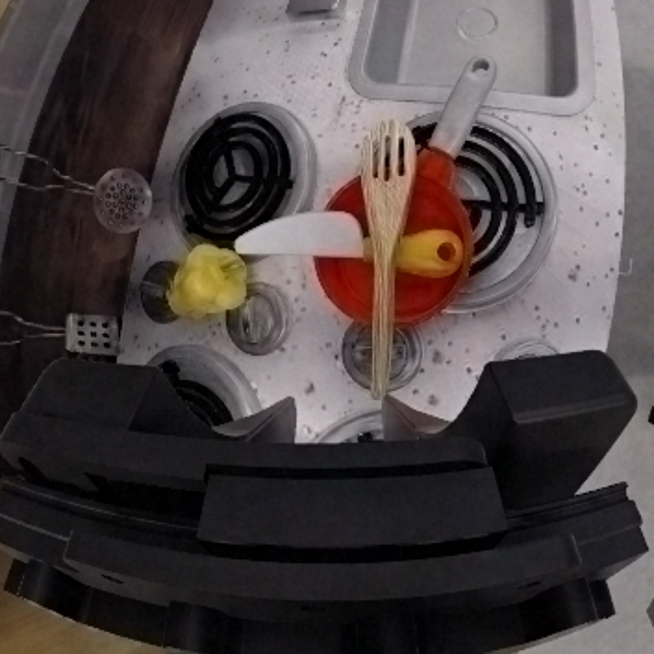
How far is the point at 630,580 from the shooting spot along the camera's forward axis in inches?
26.70

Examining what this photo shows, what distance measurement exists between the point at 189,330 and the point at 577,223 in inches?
11.62

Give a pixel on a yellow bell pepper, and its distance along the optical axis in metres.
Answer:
[215,273], 0.265 metres

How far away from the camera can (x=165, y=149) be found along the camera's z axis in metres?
0.34

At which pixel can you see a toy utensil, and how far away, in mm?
(289, 228), 233 mm

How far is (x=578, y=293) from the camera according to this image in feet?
0.73

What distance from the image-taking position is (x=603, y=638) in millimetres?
692

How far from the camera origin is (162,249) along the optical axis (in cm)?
33.9

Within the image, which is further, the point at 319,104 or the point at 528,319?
the point at 319,104

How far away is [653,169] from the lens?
651mm

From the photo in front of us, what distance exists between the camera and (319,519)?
37 millimetres

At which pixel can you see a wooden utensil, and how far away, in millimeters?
(380,195), 217 millimeters

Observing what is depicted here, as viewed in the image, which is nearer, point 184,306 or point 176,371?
point 184,306

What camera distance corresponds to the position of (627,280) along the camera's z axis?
0.69 metres

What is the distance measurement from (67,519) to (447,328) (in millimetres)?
240

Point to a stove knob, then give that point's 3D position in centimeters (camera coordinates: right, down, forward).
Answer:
(258,314), at (-4.8, -0.9, 29.0)

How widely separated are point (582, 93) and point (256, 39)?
0.913 ft

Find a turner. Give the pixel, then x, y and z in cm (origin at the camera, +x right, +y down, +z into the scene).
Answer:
[73,339], at (-17.5, 1.6, 25.3)

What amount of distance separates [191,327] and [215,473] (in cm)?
30.2

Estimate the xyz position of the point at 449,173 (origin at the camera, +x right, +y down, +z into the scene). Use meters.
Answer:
(0.066, -0.080, 0.204)

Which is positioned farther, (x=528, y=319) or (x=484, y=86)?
(x=528, y=319)

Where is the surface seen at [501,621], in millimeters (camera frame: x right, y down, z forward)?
(19, 35, 38)
